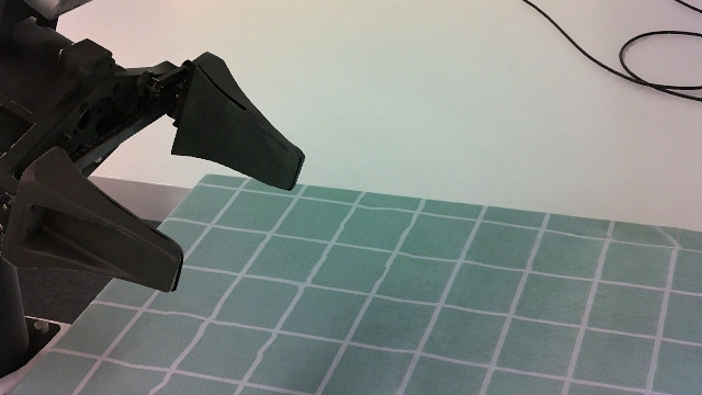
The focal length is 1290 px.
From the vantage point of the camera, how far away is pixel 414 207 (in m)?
0.807

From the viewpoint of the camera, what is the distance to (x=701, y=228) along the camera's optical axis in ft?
2.755

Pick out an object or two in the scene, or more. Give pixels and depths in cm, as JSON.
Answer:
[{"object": "thin wire", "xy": [656, 87], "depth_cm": 102.3}]

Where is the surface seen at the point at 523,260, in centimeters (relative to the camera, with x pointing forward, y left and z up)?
(75.0, -10.0, -3.7)

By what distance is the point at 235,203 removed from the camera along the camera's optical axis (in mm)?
819

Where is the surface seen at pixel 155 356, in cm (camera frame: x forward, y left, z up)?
(67.8, 10.3, -8.3)

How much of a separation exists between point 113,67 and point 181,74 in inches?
2.07

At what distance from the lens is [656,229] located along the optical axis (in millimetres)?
775

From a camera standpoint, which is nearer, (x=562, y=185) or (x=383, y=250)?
(x=383, y=250)

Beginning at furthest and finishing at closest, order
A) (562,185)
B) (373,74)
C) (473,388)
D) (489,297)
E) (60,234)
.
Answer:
(373,74) → (562,185) → (489,297) → (473,388) → (60,234)

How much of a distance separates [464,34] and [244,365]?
54.9 cm

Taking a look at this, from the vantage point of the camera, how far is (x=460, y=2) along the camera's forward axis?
1.211 m

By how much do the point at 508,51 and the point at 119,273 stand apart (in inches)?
24.76

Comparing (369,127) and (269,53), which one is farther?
(269,53)

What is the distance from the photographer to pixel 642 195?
0.880 meters

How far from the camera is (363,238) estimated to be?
776mm

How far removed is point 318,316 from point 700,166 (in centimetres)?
34.8

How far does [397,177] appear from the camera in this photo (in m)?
0.914
